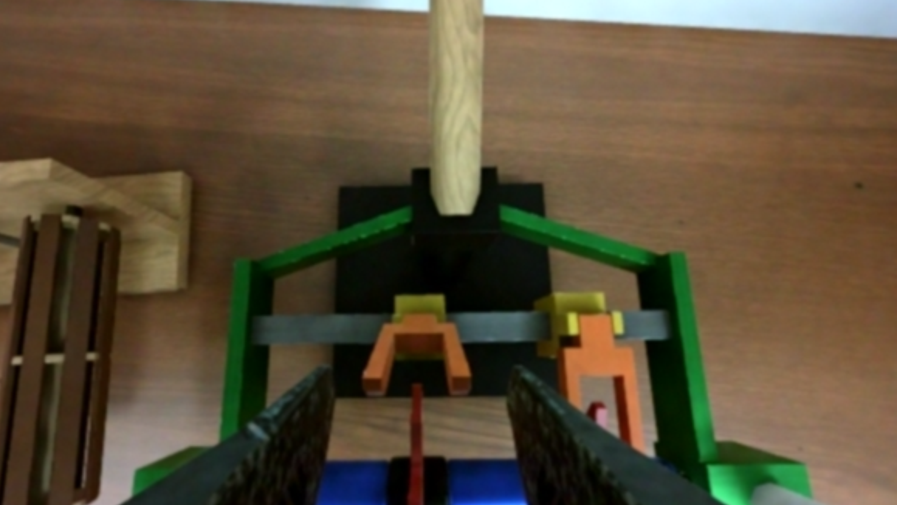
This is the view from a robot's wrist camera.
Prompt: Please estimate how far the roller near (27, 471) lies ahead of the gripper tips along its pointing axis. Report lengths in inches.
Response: 1.0 inches.

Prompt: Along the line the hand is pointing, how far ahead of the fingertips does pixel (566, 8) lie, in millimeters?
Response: 330 millimeters.

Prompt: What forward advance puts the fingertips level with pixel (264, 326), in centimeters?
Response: 3.8 centimeters.

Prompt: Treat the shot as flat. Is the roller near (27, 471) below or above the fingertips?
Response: Below.

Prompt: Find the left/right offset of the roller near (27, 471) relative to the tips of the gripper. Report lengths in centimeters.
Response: 20.8 centimeters to the left.

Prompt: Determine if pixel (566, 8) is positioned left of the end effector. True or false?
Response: False.

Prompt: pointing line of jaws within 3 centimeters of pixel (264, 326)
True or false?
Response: False.

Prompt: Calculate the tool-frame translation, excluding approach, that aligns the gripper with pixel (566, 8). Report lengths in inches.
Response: 5.6 inches to the right, 6.3 inches up.

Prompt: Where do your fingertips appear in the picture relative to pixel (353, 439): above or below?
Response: Above.

